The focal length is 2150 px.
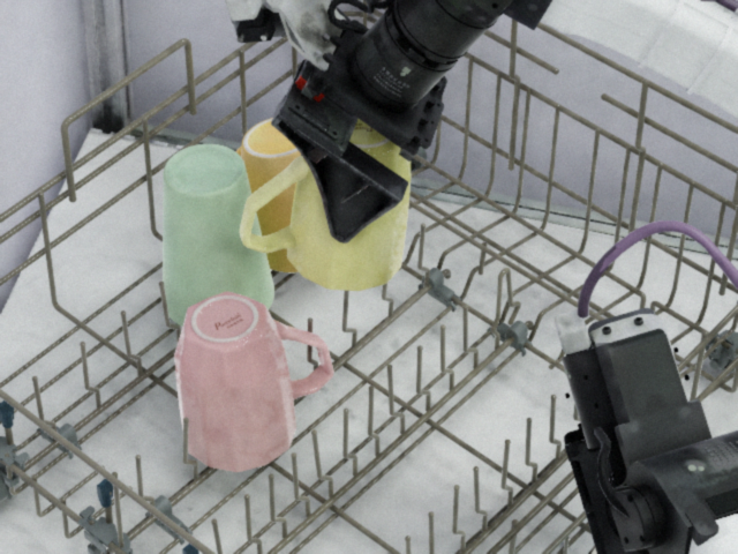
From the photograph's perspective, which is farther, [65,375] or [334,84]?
[65,375]

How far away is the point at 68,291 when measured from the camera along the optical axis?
1.730m

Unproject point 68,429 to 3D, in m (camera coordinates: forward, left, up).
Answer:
(1.573, 0.220, -0.112)

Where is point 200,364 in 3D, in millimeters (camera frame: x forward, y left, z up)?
(1498, 118, -61)

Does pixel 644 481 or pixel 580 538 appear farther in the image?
pixel 580 538

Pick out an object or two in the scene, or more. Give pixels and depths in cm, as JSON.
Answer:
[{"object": "wire dish rack", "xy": [118, 540], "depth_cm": 147.1}, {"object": "pink cup", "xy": [243, 411], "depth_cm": 151.5}]

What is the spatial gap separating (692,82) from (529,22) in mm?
108

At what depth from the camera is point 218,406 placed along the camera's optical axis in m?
1.512

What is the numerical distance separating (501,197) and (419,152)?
0.323 feet

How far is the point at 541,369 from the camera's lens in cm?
169.1

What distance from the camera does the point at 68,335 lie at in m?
1.659

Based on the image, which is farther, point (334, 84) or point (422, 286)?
point (422, 286)

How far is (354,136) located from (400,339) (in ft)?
0.946

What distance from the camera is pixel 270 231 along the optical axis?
1.668 meters

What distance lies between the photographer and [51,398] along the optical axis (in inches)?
65.20

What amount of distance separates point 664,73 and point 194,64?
0.627 m

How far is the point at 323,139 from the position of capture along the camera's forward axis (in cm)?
139.3

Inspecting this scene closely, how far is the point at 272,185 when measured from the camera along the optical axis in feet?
4.859
